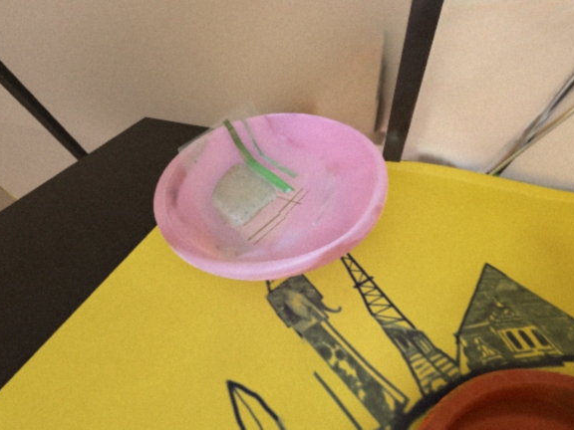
Which is closer to the camera if you compare the spot at pixel (544,367) and the spot at pixel (345,211)?
Answer:
the spot at pixel (544,367)
Given 10 centimetres, is the spot at pixel (522,301) nearer the camera than that? Reply YES or NO.
Answer:
NO
What depth would a depth sensor at the camera report for the spot at pixel (176,213)? In centimeters, please. Roughly is fine.
Answer:
25 centimetres
Guess how far the spot at pixel (460,414) is from the lens. In centimeters, please. Roughly is fine.
Answer:
16 centimetres
Camera distance of the spot at pixel (182,237)? In centimeters, please. Roughly is fine.
Answer:
21 centimetres
